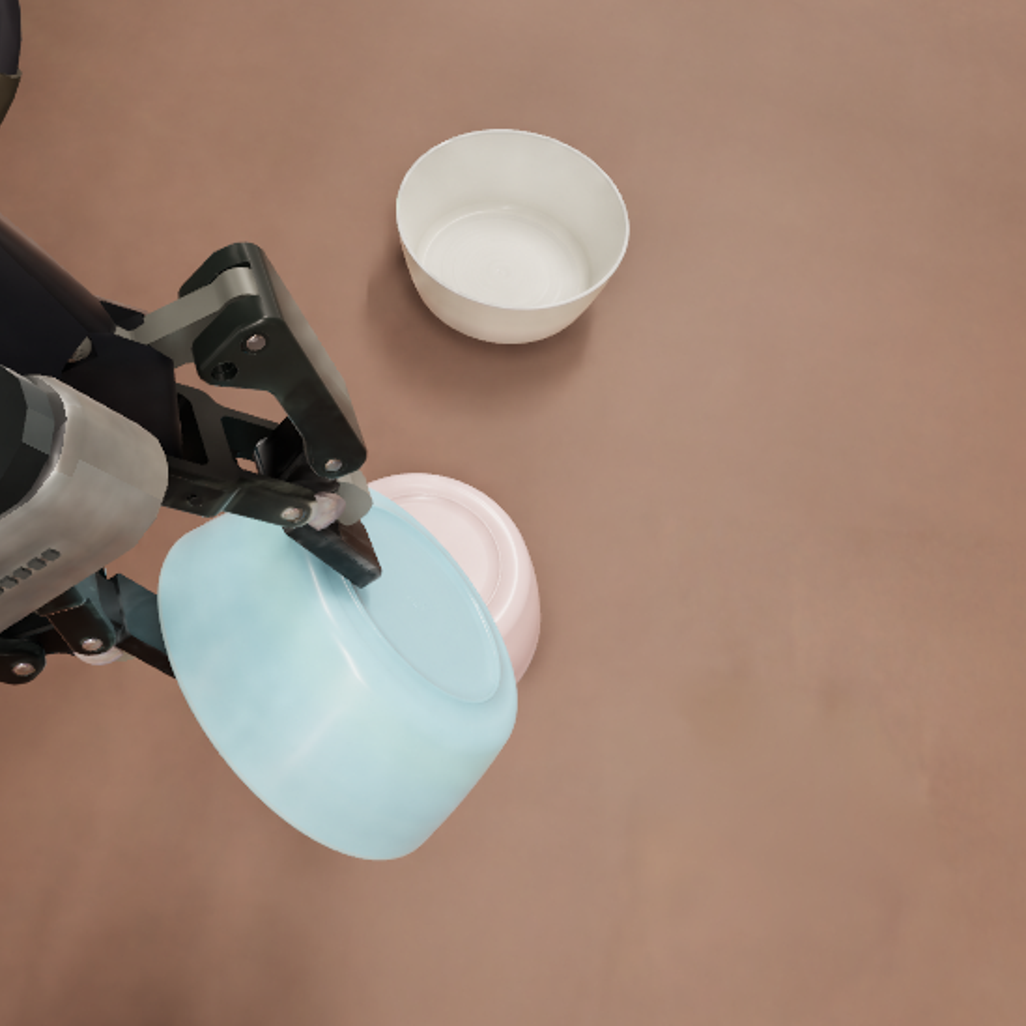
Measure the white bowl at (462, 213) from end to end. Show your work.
Real span ~ 12.0 cm
Edge pixels: (428, 308), (582, 153)
Apparent span = sqrt((582 - 428)**2 + (308 - 153)**2) = 218 px
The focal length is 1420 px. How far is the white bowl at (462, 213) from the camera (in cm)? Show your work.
Distance from the camera = focal length * real span / apparent span = 1420 * 12.0 / 218 = 78.2 cm
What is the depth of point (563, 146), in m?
0.75
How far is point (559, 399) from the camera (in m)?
0.73
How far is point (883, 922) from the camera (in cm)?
61.3
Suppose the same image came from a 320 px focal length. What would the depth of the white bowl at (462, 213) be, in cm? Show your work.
Distance from the camera = focal length * real span / apparent span = 320 * 12.0 / 218 = 17.6 cm
